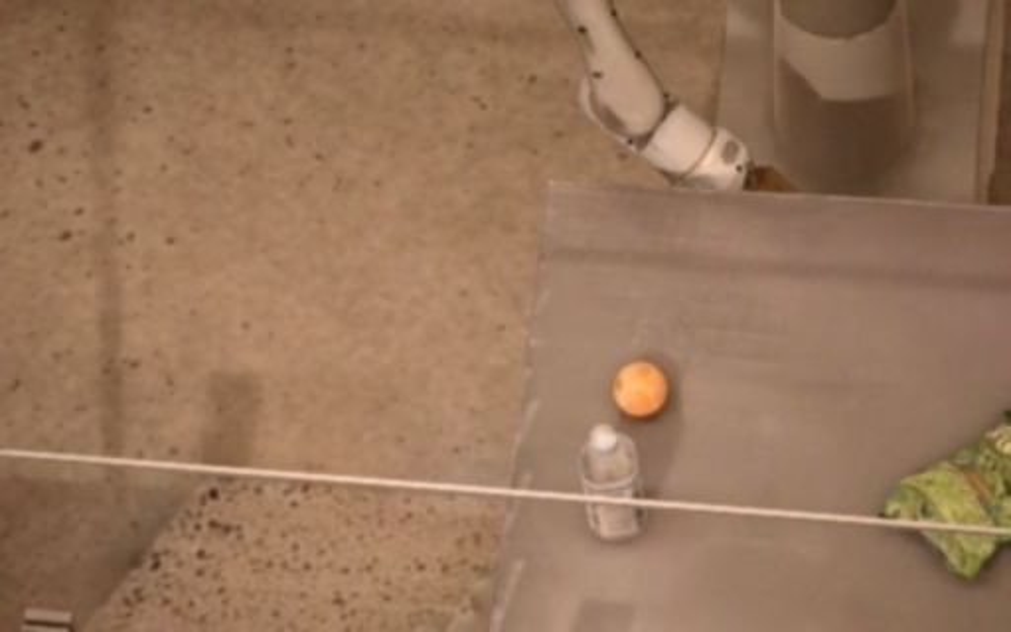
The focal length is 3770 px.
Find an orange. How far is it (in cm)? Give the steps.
Position in the image: (640, 384)
Opposite edges: (640, 361), (640, 416)
Size in the image = 416 − 361 = 55 px
Real size ≈ 5.9 cm
Depth = focal length × real size ÷ size in the image = 3770 × 5.9 ÷ 55 = 404.4 cm
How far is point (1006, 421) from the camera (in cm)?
403.2
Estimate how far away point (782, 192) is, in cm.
432.7
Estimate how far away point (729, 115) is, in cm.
491.9
